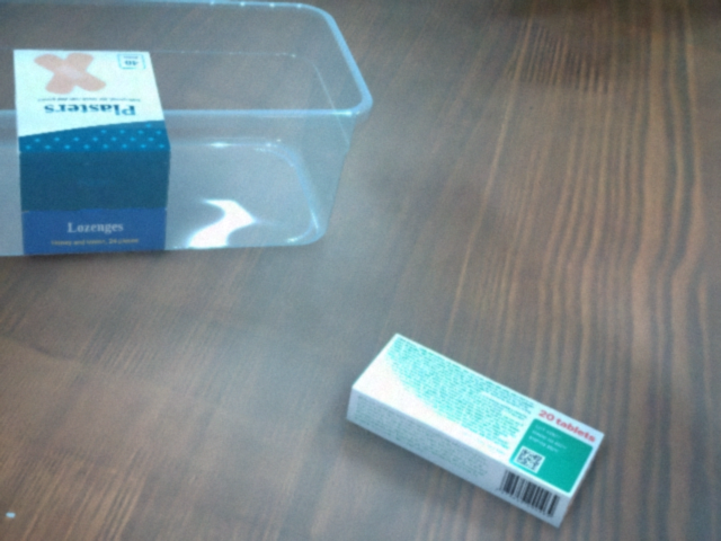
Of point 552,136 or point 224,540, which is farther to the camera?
point 552,136

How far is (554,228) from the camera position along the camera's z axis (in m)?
0.72

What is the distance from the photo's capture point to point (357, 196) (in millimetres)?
715

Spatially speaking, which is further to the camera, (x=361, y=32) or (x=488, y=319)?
(x=361, y=32)

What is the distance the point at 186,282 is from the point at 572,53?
44.7cm

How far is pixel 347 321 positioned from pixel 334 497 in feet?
0.41

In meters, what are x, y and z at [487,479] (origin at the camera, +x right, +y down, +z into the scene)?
(0.061, 0.101, 0.535)

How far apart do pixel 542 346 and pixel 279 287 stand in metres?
0.15

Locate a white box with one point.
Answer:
[408,396]

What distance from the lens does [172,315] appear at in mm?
602

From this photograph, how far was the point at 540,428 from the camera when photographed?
0.54 metres

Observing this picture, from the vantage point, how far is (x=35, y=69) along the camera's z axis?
0.64 meters

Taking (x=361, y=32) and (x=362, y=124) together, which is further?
(x=361, y=32)

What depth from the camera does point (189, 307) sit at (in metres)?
0.61

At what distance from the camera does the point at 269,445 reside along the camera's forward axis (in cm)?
54.1

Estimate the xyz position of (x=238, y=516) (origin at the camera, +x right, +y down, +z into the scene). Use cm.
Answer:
(-5.6, 11.2, 50.6)

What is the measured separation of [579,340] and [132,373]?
0.833 ft

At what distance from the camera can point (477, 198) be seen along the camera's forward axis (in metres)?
0.73
